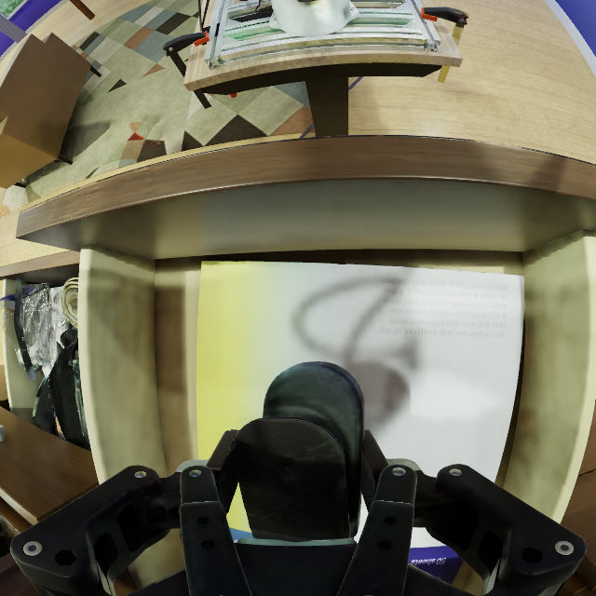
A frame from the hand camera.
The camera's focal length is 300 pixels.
Question: Give the depth of point (362,128) relative to the camera. Report lengths in inches. No need to be exact.
Answer: 46

Question: Guess how far point (401,48) is from the lens. Report lengths in inches. No need to be exact.
Answer: 17

Question: Relative to the camera, is point (450,77) nearer than point (486,425)? (Y/N)
Answer: N.

Question: What's the depth to point (367,339)? Report lengths in inches. No need to be exact.
Answer: 7

Question: How far does point (353,6) lie from the point of view of this shot? Report lengths in inches. No need to be exact.
Answer: 16

Question: From the viewpoint of this shot, is point (541,494) under 2.7in away? (Y/N)
Answer: N.

Question: What's the length of the vector from point (541,494) to point (367,339)? Report lengths in inches. No need to be exact.
Answer: 6

Question: What's the distance between point (486,425) and point (401,48)? Report lengths in inches. No need to be exact.
Answer: 26

